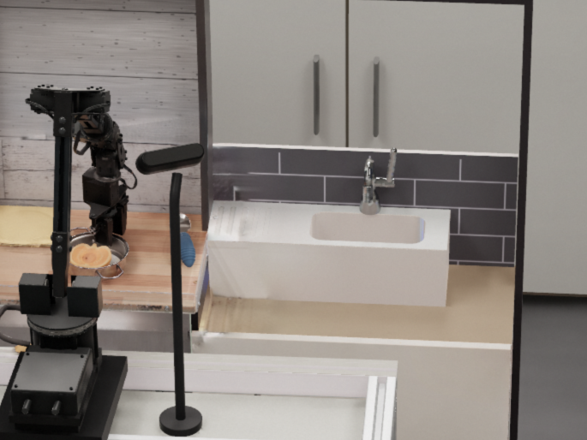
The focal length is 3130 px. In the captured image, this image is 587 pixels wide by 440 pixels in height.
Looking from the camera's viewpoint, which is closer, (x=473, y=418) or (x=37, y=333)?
(x=37, y=333)

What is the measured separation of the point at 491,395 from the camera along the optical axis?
4521 mm

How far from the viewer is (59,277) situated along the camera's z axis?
4187 mm

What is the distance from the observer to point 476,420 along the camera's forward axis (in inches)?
179.00

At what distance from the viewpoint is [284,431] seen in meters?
4.26

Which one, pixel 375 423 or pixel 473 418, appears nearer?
pixel 375 423

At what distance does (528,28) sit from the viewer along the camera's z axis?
4.38m

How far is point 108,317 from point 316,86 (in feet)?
2.60

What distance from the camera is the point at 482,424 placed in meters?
4.55

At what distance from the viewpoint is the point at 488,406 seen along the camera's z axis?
453.1 cm

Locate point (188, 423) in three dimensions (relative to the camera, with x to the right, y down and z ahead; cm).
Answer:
(-14.3, 27.7, 425.6)

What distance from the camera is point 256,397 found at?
170.35 inches

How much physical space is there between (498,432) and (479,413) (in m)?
0.04

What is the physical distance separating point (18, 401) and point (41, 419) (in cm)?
3.9

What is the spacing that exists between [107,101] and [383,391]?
0.55 meters

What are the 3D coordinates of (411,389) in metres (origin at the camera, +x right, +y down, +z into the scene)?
(0.171, 0.246, 4.528)
